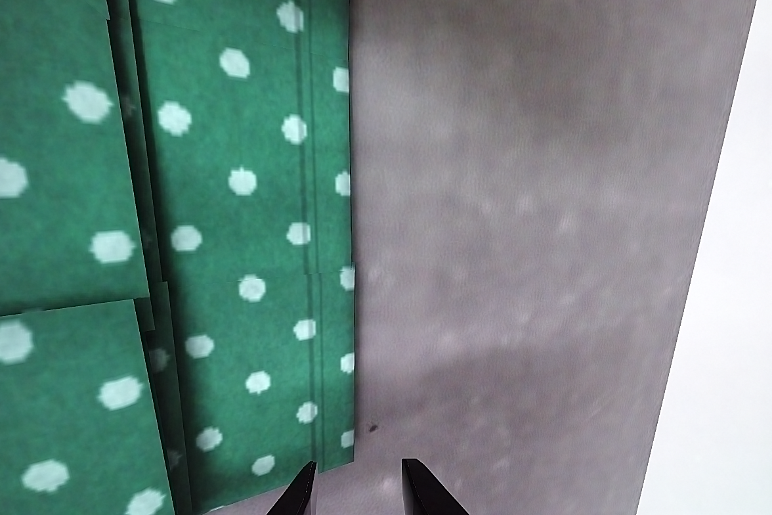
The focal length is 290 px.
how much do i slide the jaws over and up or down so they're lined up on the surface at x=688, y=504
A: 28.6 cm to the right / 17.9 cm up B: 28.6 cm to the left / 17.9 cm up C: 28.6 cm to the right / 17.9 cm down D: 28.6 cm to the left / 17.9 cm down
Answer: C
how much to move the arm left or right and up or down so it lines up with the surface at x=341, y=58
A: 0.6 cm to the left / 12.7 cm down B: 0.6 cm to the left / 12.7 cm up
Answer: B
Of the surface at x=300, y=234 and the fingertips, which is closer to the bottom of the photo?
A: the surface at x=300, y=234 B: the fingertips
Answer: B
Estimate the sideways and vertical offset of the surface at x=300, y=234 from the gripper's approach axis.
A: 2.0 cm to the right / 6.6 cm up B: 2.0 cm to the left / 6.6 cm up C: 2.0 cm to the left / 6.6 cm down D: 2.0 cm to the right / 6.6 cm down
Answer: B
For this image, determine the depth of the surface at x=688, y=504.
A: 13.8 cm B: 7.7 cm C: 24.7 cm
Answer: C
